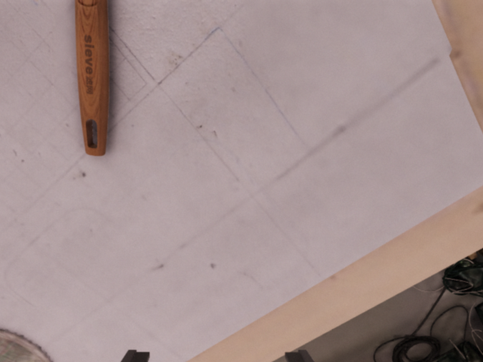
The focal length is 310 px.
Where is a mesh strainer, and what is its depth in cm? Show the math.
Location: (94, 28)
Edge pixels: (77, 78), (109, 77)
Span in the image = sqrt((109 - 77)**2 + (78 - 77)**2) = 32 px
Actual span ~ 2.3 cm
Depth = focal length * actual span / span in the image = 310 * 2.3 / 32 = 22.3 cm
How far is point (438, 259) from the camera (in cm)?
34.4
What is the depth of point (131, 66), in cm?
23.8
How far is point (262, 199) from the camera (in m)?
0.29
